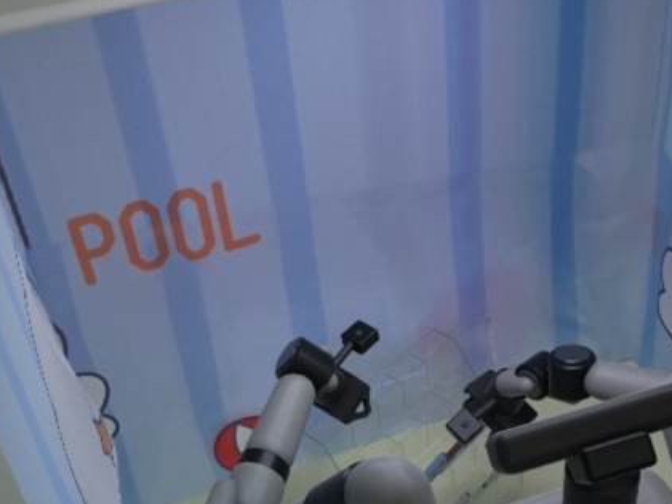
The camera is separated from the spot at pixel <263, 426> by 113.9 cm.
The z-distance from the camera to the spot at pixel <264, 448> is 111.5 cm.
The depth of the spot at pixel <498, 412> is 139.9 cm.
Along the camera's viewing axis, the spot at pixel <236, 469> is 110.2 cm out.
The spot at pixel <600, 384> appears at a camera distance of 124.2 cm.
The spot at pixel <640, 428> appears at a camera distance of 73.7 cm.
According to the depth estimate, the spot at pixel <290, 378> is 119.0 cm from the camera.
